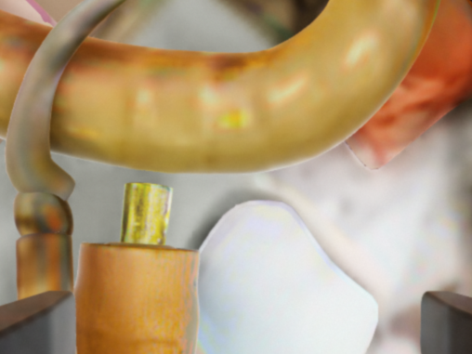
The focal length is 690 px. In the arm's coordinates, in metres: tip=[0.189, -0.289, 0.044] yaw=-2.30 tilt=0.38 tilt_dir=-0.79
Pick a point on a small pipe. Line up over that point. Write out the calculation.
Small pipe: at (32, 106)
Spot straight below the gripper: (227, 320)
Gap right in the image ≈ -0.054 m
Gap up in the image ≈ 0.054 m
Image right, in the arm's axes = (cos(yaw), sin(yaw)) = (cos(-2.30), sin(-2.30)) = (-0.666, -0.746)
Image up, in the arm's axes = (-sin(yaw), cos(yaw)) = (0.746, -0.666)
Move = gap right × image right + gap up × image up = -0.054 × (-0.666, -0.746) + 0.054 × (0.746, -0.666) = (0.076, 0.004) m
New position = tip + move = (0.189, -0.289) + (0.076, 0.004) = (0.265, -0.285) m
Distance to move = √(0.076² + 0.004²) = 0.076 m
Already lined up (within 0.02 m)? 0.076 ≥ 0.02, so no
